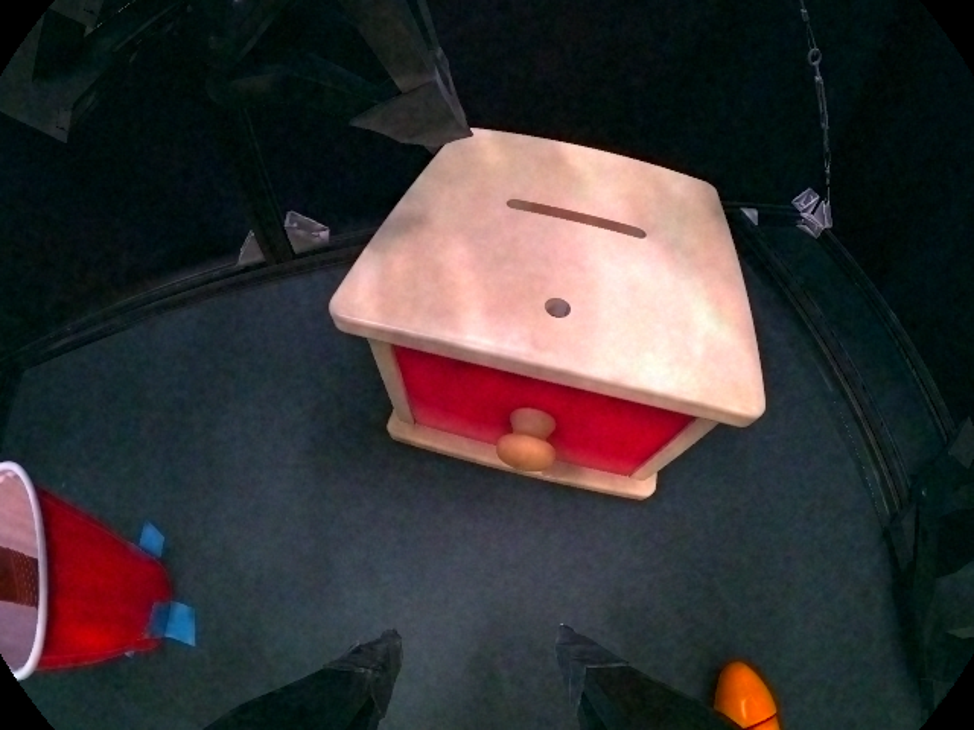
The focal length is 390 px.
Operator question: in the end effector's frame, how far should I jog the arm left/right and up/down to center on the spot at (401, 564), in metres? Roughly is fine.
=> 0.04 m to the left, then 0.02 m down.
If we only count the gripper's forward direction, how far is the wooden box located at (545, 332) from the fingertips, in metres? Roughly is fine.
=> 0.02 m.
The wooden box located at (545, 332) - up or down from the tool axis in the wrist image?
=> Up.
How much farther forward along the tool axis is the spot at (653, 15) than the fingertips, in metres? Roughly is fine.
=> 0.11 m.
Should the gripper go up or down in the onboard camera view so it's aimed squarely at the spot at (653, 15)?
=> Up.
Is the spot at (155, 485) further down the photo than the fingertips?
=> No.
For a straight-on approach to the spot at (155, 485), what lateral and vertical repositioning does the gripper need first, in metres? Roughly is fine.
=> 0.21 m to the left, then 0.00 m up.
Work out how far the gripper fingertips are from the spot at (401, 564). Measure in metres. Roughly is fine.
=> 0.08 m.
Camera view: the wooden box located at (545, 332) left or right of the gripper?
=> Right.
